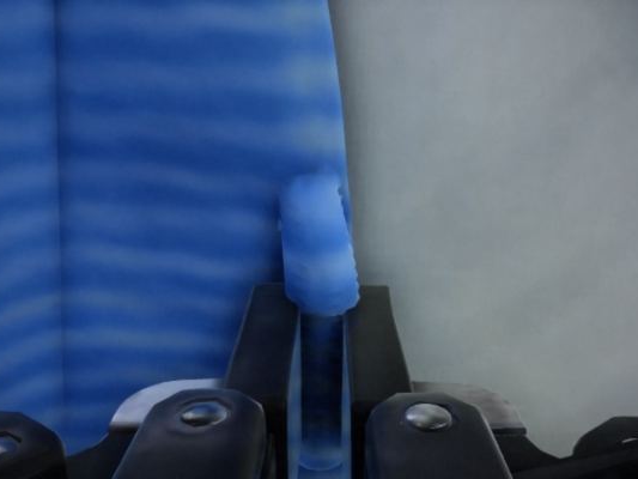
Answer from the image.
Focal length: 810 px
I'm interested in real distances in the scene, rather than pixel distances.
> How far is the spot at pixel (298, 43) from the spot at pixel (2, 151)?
4.2 centimetres
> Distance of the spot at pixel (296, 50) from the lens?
10.9 centimetres
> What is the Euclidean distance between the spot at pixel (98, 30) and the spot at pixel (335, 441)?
6.6 centimetres
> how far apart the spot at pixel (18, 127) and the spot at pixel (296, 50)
3.9 centimetres
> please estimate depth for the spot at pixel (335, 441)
11.7 centimetres
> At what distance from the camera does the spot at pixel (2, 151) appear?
10.9 centimetres
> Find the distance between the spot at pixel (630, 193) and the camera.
12.7 centimetres
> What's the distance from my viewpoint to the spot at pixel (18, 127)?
11.0 centimetres
